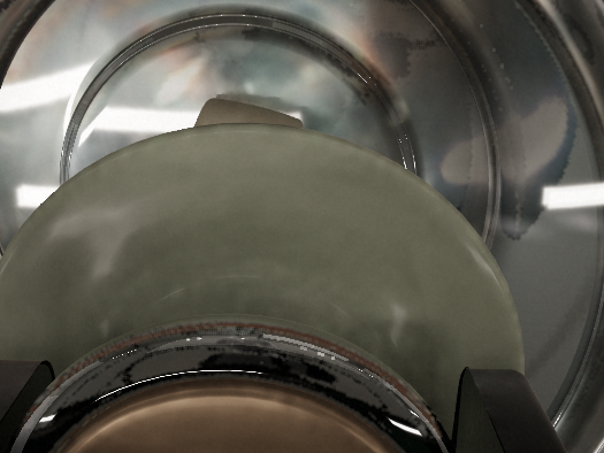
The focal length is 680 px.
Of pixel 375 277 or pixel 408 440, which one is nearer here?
pixel 408 440

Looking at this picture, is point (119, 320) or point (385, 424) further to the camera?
point (119, 320)

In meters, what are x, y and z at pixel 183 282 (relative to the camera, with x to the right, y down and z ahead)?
(-0.014, 0.006, 0.079)

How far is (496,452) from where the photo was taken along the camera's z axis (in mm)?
64

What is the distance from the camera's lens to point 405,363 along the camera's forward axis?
83 millimetres

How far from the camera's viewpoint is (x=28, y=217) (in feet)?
0.27

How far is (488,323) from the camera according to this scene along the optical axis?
0.08 meters

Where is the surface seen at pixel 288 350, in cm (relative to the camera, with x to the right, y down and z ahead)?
(-0.1, 1.1, 5.8)

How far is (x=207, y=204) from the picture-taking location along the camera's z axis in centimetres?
7.8

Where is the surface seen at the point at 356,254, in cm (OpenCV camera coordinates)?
(0.6, 0.3, 8.0)

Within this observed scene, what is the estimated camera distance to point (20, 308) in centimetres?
8.4

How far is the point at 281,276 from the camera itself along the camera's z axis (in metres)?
0.08

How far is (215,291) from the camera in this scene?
0.08 m

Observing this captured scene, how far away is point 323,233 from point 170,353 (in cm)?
2.7

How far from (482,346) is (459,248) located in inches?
0.53

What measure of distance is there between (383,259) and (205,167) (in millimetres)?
23

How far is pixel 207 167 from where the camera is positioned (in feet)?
0.25

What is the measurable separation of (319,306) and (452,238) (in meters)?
0.02

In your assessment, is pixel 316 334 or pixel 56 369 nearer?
pixel 316 334

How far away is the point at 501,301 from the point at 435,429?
27mm

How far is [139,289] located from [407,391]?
0.115 feet
